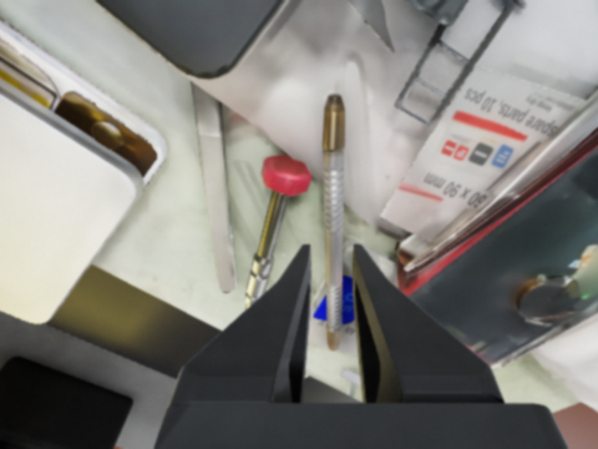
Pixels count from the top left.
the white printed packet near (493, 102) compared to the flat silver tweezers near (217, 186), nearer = the white printed packet
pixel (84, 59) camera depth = 125 millimeters
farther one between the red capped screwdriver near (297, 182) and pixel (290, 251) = pixel (290, 251)
